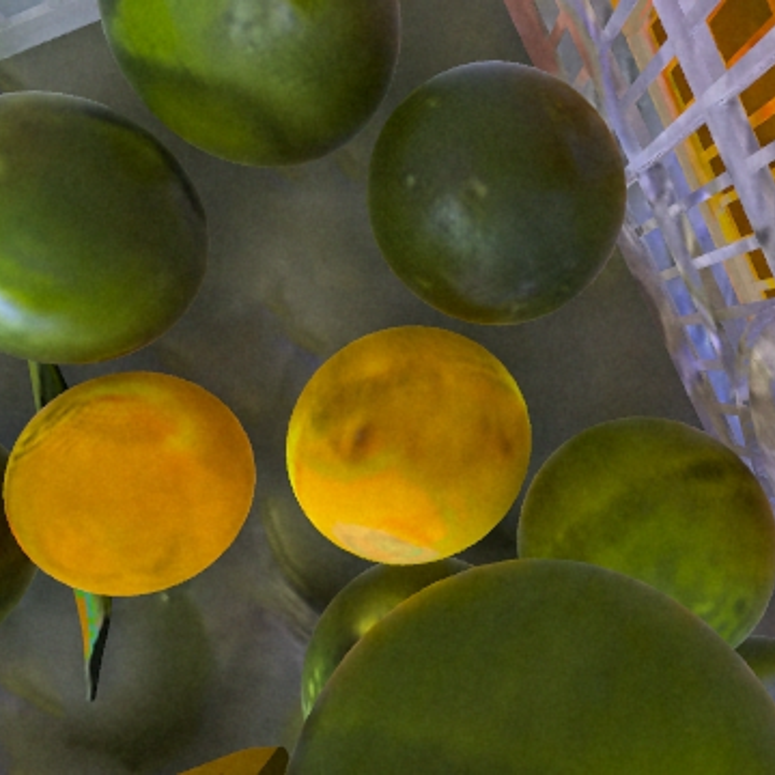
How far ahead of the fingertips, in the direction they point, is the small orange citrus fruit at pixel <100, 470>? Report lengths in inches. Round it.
about 2 inches

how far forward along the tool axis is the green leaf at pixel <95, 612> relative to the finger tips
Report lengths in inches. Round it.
about 3 inches

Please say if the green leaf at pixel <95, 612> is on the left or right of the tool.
left

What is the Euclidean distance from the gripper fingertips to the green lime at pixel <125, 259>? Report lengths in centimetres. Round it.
about 12 centimetres

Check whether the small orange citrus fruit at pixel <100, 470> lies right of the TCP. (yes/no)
no

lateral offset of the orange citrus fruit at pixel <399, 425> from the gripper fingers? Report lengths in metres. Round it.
left 0.03 metres

